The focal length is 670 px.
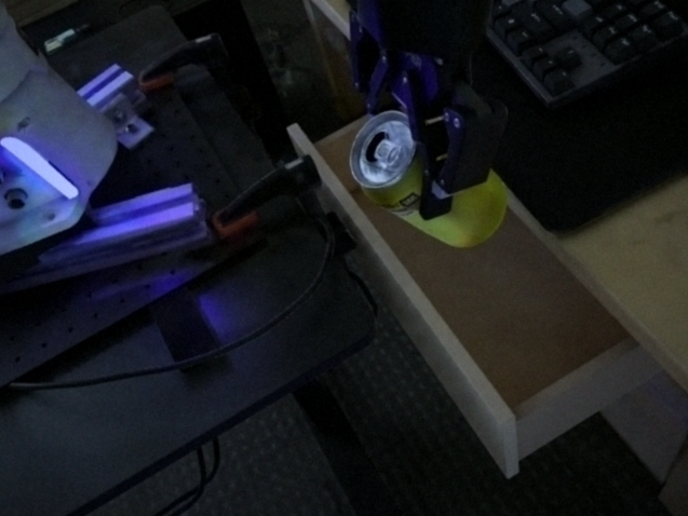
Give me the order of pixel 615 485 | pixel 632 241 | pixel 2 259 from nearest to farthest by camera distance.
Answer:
1. pixel 632 241
2. pixel 2 259
3. pixel 615 485

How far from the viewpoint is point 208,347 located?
549 mm

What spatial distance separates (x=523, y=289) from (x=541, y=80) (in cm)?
20.8

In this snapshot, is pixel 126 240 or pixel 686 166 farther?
pixel 126 240

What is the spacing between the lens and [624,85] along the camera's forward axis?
1.880 feet

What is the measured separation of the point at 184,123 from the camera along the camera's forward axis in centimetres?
71.5

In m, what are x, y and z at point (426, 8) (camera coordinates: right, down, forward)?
(0.041, -0.126, 0.335)

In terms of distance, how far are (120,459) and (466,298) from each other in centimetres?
35.7

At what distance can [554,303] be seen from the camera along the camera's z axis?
2.136ft

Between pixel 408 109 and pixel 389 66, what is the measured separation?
0.098 ft

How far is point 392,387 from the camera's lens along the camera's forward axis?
1.295 metres

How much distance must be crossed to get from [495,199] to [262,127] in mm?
1243

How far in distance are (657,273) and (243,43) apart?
119.2cm

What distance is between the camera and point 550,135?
56.1 centimetres

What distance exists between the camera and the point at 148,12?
2.893 feet

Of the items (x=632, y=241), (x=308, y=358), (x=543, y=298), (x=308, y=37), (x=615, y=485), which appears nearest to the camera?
(x=632, y=241)

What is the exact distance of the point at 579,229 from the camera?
0.510 meters

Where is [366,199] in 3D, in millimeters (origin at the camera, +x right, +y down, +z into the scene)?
(27, -69, 782)

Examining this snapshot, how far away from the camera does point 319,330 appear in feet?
1.796

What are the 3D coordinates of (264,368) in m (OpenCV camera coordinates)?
(-0.065, 0.090, 0.539)

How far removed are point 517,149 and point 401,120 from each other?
0.533 ft

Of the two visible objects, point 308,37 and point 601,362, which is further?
point 308,37

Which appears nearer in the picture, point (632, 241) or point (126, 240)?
point (632, 241)
